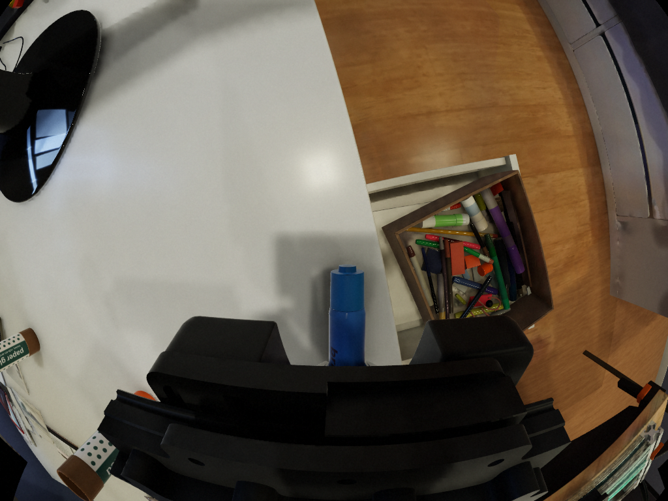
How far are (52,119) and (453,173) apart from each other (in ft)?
1.671

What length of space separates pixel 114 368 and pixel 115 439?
213mm

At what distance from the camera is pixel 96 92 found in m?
0.138

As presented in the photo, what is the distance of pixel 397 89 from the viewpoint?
813 millimetres

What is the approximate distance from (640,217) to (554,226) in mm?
447

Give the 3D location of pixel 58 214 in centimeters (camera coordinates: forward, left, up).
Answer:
(15.2, 22.9, 3.0)

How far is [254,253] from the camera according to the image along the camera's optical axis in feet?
0.502

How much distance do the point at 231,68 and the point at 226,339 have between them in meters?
0.162

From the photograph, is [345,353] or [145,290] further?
[145,290]

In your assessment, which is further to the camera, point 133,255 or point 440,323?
point 133,255

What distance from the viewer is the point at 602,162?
2.624ft

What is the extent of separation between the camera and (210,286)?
156 mm

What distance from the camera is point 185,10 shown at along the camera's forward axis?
0.129 m

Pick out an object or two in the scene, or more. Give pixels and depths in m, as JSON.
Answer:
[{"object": "blue cylinder", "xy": [353, 340], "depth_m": 0.133}, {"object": "green pen", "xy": [505, 295], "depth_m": 0.403}, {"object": "green glue stick", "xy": [460, 218], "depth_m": 0.391}, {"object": "red eraser", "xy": [455, 250], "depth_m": 0.399}, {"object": "computer monitor", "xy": [64, 81], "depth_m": 0.126}]

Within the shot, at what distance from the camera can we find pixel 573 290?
89.9cm

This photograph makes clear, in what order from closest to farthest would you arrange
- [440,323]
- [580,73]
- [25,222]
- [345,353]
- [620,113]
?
[440,323] → [345,353] → [25,222] → [620,113] → [580,73]

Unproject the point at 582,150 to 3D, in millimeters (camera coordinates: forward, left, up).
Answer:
(813, -1065, 428)

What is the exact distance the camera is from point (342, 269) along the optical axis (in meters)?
0.134
